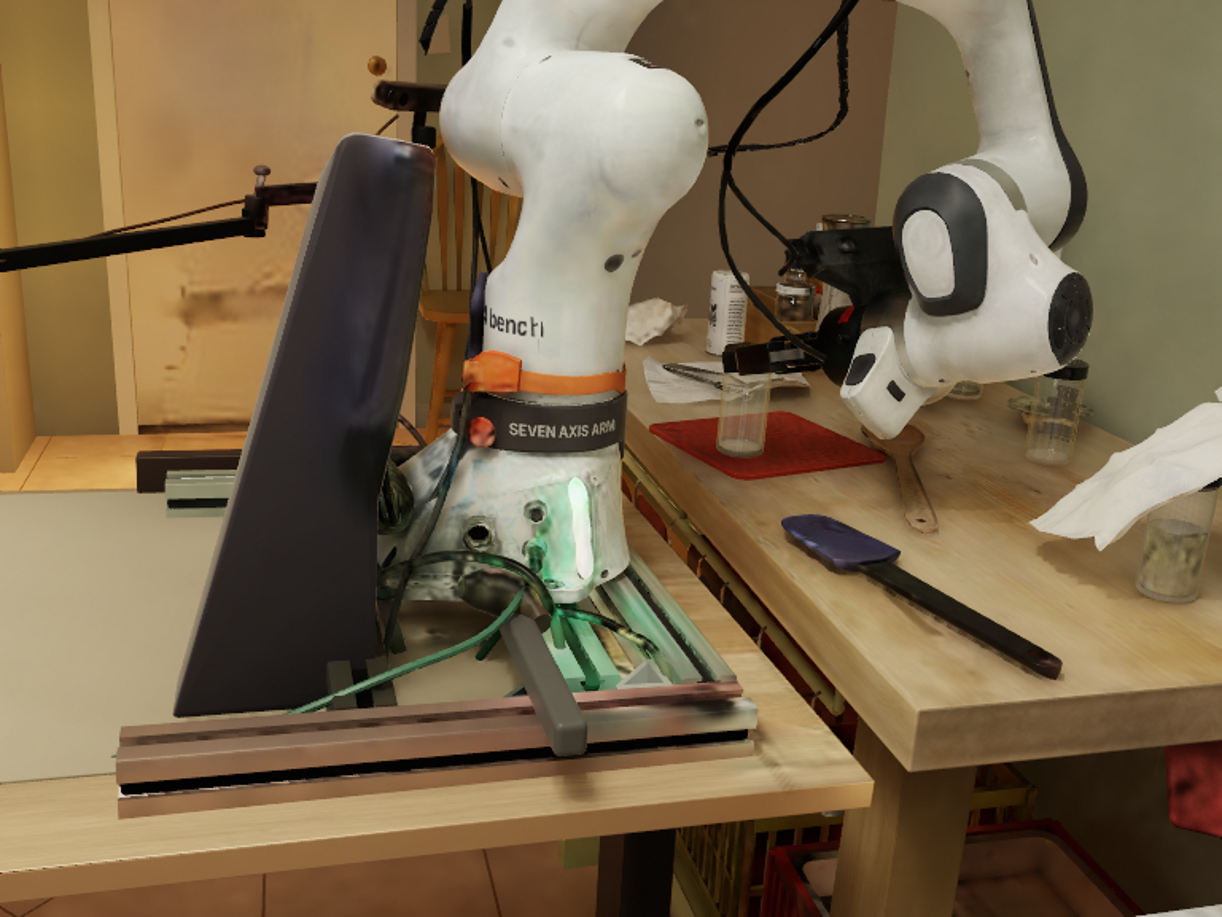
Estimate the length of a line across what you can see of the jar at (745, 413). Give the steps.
True span ≈ 4.7 cm
Edges: (719, 411), (766, 416)
Apparent span = √((766 - 719)² + (416 - 411)²) = 47 px
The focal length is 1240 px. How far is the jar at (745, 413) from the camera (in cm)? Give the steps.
Distance = focal length · true span / apparent span = 1240 · 4.7 / 47 = 124.0 cm
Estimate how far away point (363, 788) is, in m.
0.73
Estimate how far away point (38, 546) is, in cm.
105.1
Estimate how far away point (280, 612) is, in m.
0.80
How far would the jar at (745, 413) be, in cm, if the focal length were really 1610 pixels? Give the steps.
Distance = focal length · true span / apparent span = 1610 · 4.7 / 47 = 161.0 cm
